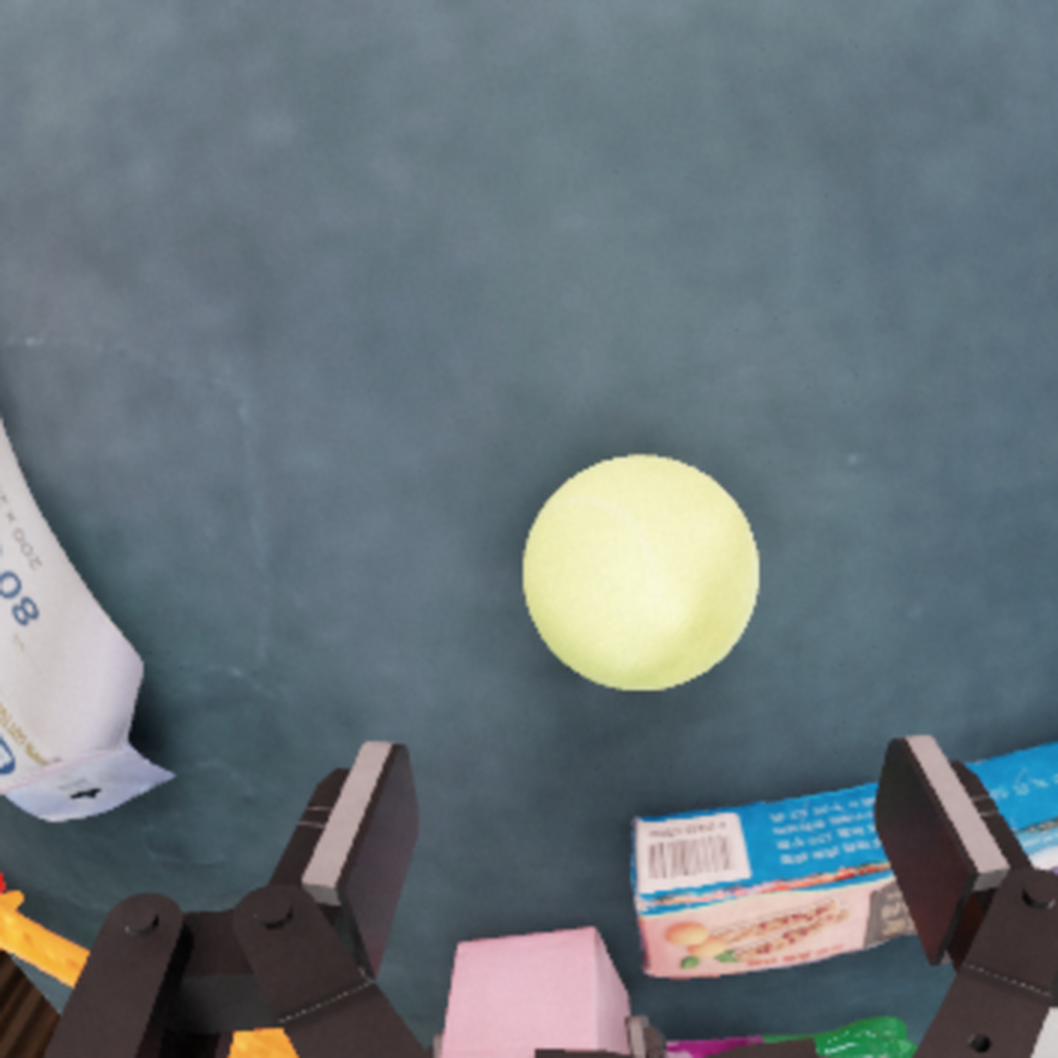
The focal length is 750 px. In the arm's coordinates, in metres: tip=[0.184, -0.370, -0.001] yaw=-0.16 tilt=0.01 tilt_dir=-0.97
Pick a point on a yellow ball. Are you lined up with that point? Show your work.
Yellow ball: pixel (599, 557)
Spot straight below the gripper: (638, 629)
Offset right in the image ≈ -0.010 m
Offset up in the image ≈ 0.017 m
Image right, in the arm's axes = (cos(yaw), sin(yaw)) = (cos(-0.16), sin(-0.16)) = (0.987, -0.159)
Image up, in the arm's axes = (-sin(yaw), cos(yaw)) = (0.159, 0.987)
Move = offset right * image right + offset up * image up = -0.010 * (0.987, -0.159) + 0.017 * (0.159, 0.987) = (-0.007, 0.018) m
Target = tip + move = (0.184, -0.370) + (-0.007, 0.018) = (0.177, -0.352) m
Distance to move = sqrt((-0.007)^2 + 0.018^2) = 0.019 m
Lined up (within 0.02 m)? 0.019 < 0.02, so yes
